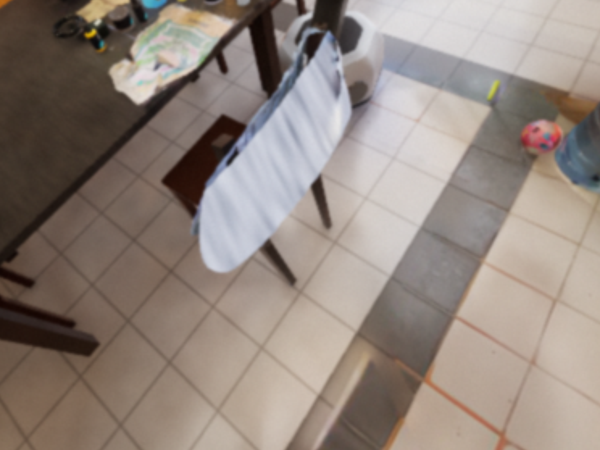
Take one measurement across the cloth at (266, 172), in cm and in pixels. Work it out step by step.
Actual span ≈ 55.4 cm
Edge pixels: (206, 266), (341, 55)
Span in the image = √((341 - 206)² + (266 - 55)²) = 250 px
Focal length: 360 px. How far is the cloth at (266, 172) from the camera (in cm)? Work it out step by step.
Depth = focal length × actual span / span in the image = 360 × 55.4 / 250 = 79.8 cm
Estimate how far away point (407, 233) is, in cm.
154.2
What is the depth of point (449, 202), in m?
1.58
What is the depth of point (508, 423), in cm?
116.9
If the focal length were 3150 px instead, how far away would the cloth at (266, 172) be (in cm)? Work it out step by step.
Depth = focal length × actual span / span in the image = 3150 × 55.4 / 250 = 698.0 cm
